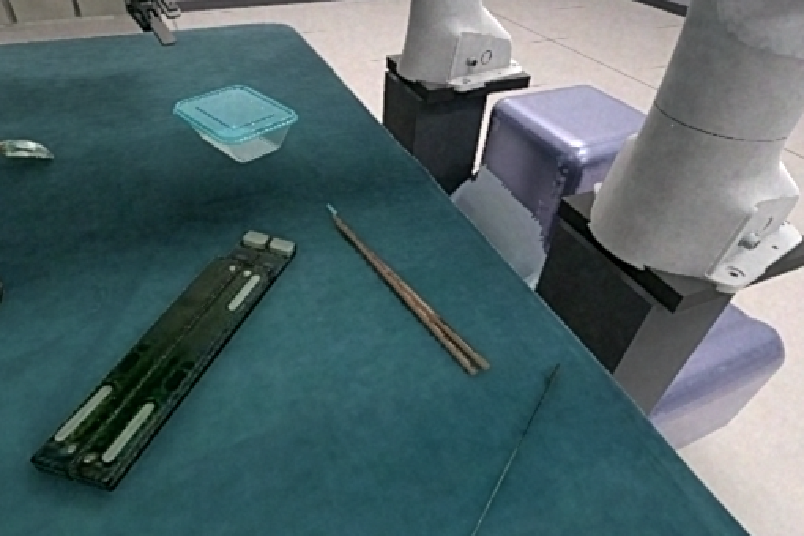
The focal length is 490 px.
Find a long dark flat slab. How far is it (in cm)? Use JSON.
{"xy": [238, 287], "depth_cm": 45.0}
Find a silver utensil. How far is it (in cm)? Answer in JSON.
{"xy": [30, 147], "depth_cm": 60.3}
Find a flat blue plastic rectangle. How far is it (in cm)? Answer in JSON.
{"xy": [241, 119], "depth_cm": 63.4}
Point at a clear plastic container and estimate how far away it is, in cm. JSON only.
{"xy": [276, 141], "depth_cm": 65.6}
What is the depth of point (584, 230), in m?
0.549
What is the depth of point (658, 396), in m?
0.657
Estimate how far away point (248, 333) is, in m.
0.428
